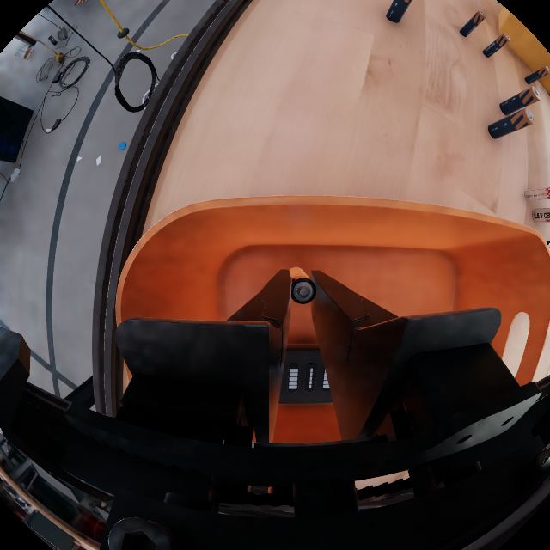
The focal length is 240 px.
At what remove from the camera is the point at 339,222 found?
86 mm

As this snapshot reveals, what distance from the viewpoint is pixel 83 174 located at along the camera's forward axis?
93.2cm

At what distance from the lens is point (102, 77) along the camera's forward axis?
0.837 metres

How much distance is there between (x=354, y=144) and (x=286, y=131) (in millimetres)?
45

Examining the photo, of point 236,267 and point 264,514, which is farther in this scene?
point 264,514

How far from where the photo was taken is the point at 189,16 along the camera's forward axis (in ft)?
2.543

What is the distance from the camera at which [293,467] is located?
0.084 ft

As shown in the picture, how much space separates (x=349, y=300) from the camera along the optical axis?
75mm

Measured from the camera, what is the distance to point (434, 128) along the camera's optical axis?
0.132 meters

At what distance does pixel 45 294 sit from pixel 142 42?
1641 millimetres

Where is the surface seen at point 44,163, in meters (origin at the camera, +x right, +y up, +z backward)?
(-1.448, 0.698, -0.917)

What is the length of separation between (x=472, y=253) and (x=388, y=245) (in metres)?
0.059

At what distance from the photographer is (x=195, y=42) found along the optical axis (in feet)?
0.367

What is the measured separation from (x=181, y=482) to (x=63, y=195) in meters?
1.566

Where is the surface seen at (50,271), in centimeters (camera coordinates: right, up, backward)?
(-134.3, 1.8, -101.5)

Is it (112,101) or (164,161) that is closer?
(164,161)

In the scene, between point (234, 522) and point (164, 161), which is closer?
point (234, 522)
